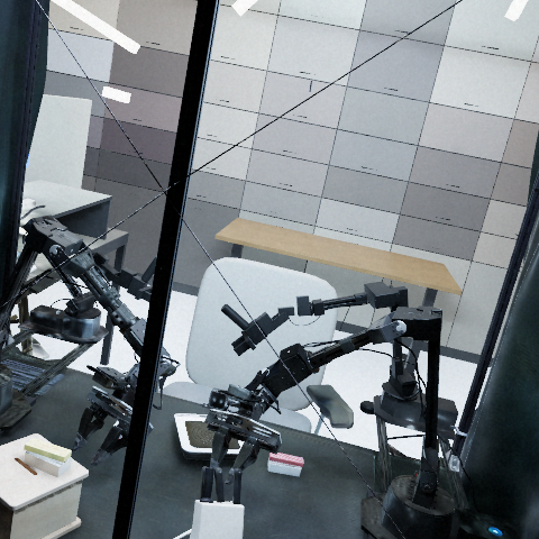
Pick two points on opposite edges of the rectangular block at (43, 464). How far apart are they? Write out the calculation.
Actual size ≈ 7.9 cm
Opposite edges: (23, 461), (70, 468)
Size in pixels = √((70 − 23)² + (468 − 461)²) = 48 px
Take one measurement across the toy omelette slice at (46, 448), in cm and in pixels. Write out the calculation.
Actual size ≈ 7.8 cm
Opposite edges: (25, 442), (69, 456)
Size in pixels = √((69 − 25)² + (456 − 442)²) = 46 px
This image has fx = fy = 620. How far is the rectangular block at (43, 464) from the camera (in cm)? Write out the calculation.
Depth = focal length × actual size ÷ size in pixels = 620 × 7.9 ÷ 48 = 102.0 cm
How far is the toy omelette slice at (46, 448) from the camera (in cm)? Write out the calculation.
Depth = focal length × actual size ÷ size in pixels = 620 × 7.8 ÷ 46 = 105.1 cm
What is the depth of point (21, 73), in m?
1.514
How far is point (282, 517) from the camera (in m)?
1.208
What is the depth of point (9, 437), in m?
1.286
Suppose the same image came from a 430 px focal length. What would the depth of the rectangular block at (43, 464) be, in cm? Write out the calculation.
Depth = focal length × actual size ÷ size in pixels = 430 × 7.9 ÷ 48 = 70.8 cm
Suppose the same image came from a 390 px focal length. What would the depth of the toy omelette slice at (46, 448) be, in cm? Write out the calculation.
Depth = focal length × actual size ÷ size in pixels = 390 × 7.8 ÷ 46 = 66.1 cm
